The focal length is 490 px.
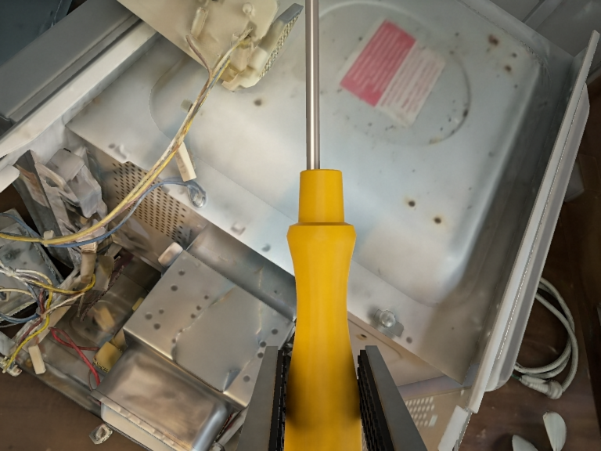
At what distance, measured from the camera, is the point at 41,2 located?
0.650 meters

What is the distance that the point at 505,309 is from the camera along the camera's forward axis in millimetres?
308

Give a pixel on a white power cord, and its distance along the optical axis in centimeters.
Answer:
[531, 380], 62.1 centimeters

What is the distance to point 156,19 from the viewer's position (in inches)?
12.02

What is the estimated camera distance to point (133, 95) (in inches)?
13.06

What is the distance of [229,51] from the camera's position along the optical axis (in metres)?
0.285

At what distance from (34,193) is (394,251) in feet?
0.861

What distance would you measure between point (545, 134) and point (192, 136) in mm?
311

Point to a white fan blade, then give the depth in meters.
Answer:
(556, 439), 0.590 meters

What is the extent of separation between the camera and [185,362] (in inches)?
11.12

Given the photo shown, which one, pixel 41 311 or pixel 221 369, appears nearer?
pixel 221 369

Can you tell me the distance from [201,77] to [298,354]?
231 millimetres

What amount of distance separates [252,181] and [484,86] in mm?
218

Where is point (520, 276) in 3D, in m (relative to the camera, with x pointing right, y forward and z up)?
(0.145, 0.322, -0.034)

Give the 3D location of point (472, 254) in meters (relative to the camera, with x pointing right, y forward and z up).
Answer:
(0.122, 0.346, -0.020)

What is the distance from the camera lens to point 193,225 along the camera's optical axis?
0.364 meters

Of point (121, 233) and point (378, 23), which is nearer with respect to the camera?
point (378, 23)

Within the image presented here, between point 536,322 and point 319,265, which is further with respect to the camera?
point 536,322

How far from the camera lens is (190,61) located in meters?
0.347

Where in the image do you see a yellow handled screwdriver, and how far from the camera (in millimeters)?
(307,422), 163 millimeters
